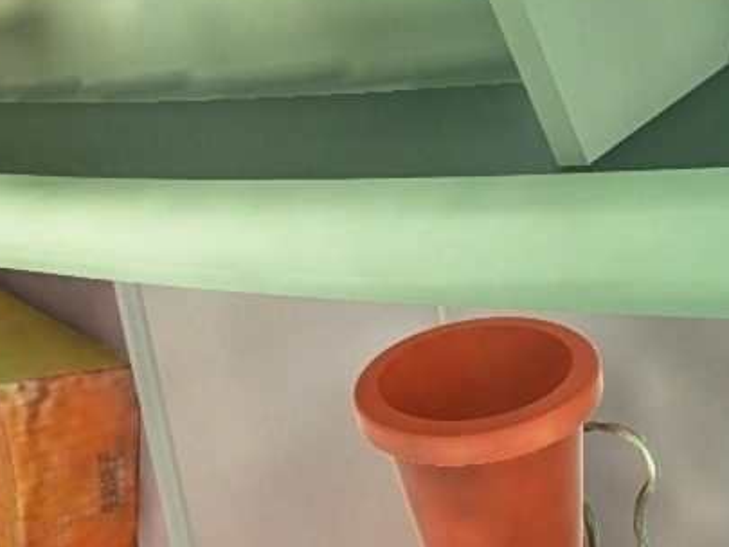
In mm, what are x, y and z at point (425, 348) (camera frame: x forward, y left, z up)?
(170, -8, -10)

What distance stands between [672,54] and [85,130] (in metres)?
0.054

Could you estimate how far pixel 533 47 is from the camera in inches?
2.55

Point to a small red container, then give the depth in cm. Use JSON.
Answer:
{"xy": [490, 524], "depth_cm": 15.5}

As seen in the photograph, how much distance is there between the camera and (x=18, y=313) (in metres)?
0.509

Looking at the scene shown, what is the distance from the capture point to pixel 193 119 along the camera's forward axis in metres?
0.104

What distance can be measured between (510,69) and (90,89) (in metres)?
0.048

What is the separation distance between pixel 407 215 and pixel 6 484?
0.418 metres

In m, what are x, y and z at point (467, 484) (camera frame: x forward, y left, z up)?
(0.152, -0.012, -0.024)

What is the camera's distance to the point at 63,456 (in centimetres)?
47.0

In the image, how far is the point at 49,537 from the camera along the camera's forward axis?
0.474 metres

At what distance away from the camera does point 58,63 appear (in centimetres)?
12.5

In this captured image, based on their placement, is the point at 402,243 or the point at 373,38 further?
the point at 373,38

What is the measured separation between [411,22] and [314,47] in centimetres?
1.0

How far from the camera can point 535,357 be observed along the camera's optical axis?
0.168 metres

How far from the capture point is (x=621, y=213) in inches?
2.52

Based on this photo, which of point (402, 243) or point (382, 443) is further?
point (382, 443)
